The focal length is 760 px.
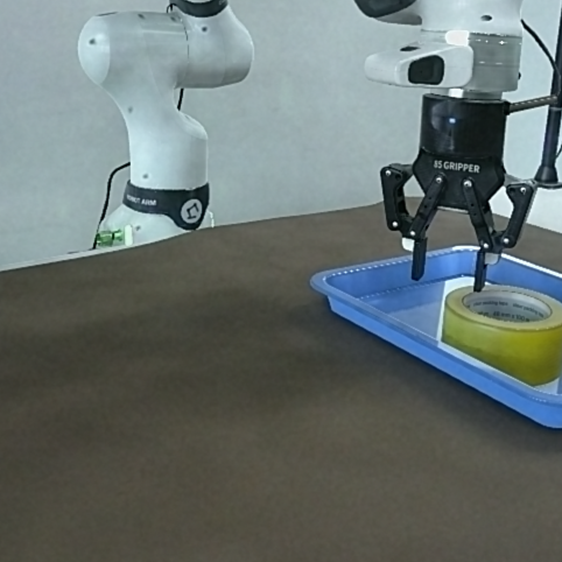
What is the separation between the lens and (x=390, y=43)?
1949mm

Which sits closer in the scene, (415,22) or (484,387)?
(484,387)

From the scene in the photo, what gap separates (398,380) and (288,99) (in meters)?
1.258

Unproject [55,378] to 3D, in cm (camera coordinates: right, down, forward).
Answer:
(-18.0, 7.5, 67.1)

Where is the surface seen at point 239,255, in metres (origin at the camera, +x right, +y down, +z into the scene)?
(-0.049, -0.034, 0.963)

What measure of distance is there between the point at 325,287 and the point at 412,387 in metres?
0.155

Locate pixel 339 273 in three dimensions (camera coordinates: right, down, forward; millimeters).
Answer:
(63, -9, 807)

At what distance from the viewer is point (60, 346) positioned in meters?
0.728

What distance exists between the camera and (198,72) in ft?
3.542

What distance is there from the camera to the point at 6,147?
145.5 cm

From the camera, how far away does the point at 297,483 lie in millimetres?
529

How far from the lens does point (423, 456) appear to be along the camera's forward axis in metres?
0.556

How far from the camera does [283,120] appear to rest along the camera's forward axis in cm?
181.3

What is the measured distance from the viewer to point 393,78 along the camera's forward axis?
57.6cm

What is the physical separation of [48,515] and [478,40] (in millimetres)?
444

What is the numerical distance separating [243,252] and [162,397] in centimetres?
36.2

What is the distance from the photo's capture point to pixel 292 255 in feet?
3.180

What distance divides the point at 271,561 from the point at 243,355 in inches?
10.63

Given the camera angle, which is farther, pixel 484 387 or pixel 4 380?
pixel 4 380

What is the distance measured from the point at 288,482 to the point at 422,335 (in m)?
0.188
